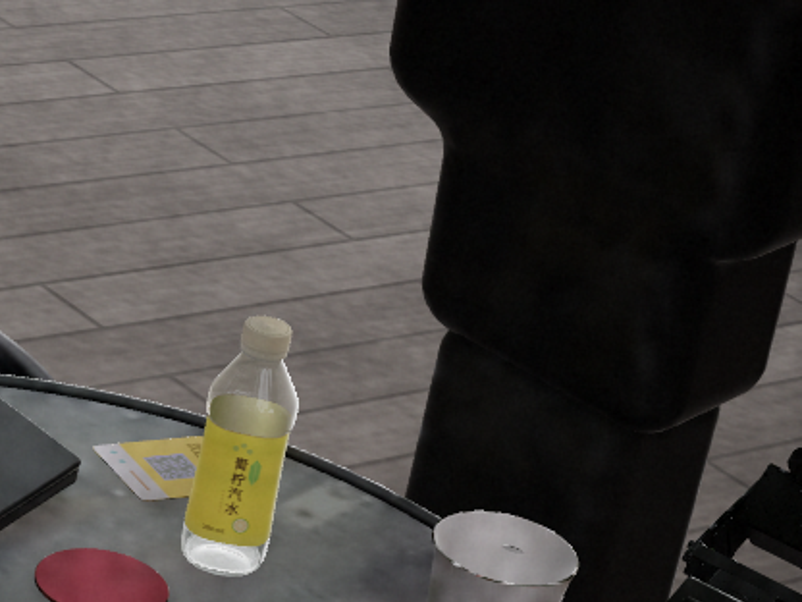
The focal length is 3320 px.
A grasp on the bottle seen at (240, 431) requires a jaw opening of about 5 cm.
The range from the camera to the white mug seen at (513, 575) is 211 cm.
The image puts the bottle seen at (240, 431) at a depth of 210 cm.
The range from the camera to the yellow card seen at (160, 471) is 227 cm.
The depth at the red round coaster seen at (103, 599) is 210 cm.
